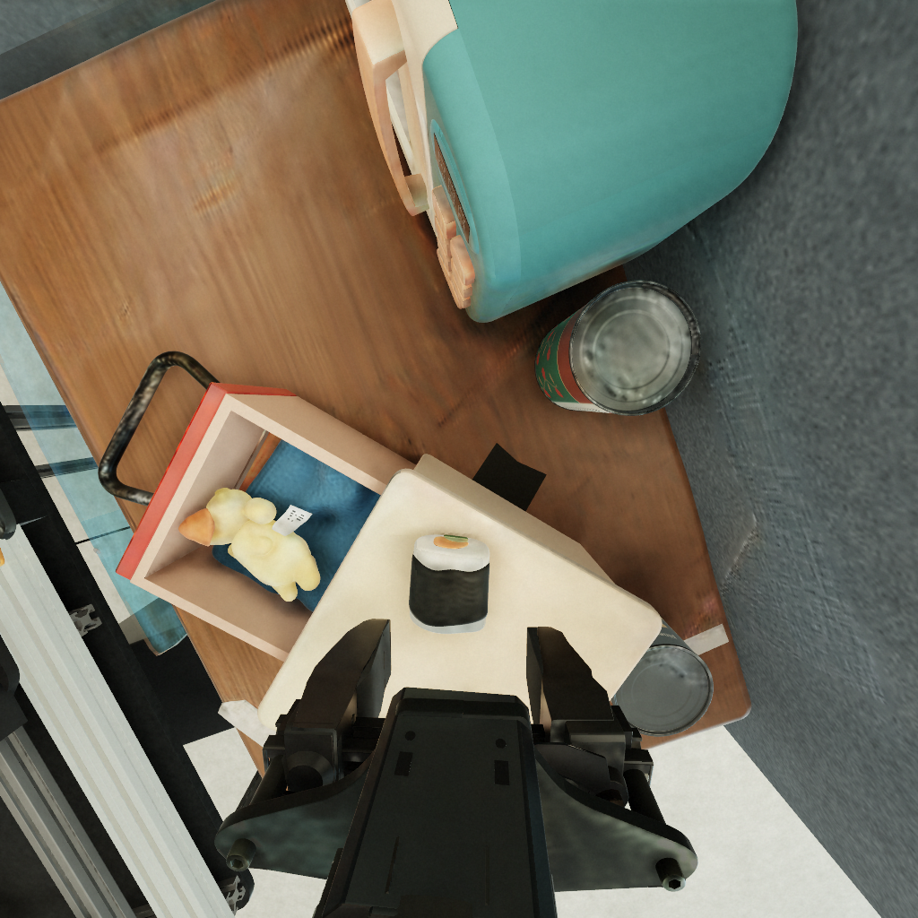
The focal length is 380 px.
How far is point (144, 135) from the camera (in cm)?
24.1
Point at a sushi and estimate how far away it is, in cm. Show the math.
Location: (435, 561)
Endpoints: (447, 633), (451, 535)
Size in pixels = sqrt((451 - 447)^2 + (633 - 535)^2) = 98 px
Actual size: about 3.9 cm
Distance = focal length * actual size / size in pixels = 380 * 3.9 / 98 = 15.1 cm
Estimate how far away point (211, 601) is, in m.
0.205
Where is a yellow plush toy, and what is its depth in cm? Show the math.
Location: (283, 559)
Endpoints: (209, 500), (318, 569)
Size in pixels = sqrt((318 - 209)^2 + (569 - 500)^2) = 129 px
Actual size: about 6.7 cm
Distance = focal length * actual size / size in pixels = 380 * 6.7 / 129 = 19.7 cm
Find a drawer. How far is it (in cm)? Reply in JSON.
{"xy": [220, 597], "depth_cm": 21.1}
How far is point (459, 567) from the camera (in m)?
0.150
